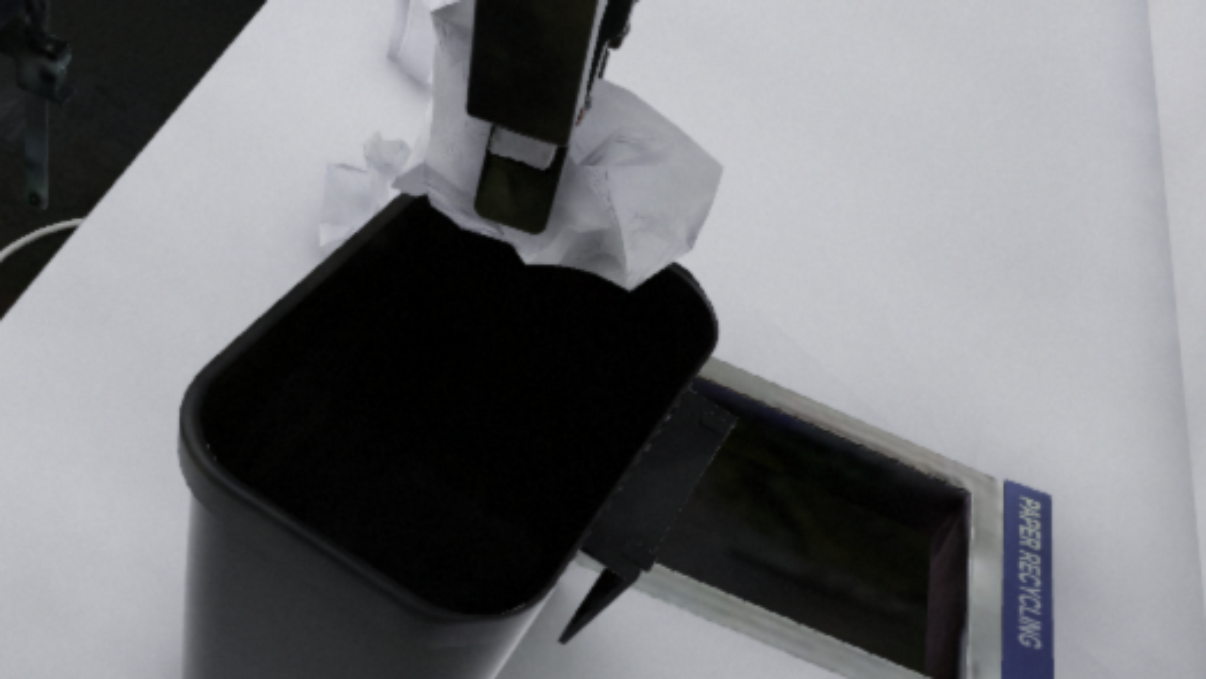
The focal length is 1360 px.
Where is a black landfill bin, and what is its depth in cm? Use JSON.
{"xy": [353, 452], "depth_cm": 57.6}
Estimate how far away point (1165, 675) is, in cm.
66.5
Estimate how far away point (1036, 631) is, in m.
0.657
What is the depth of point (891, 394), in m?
0.741
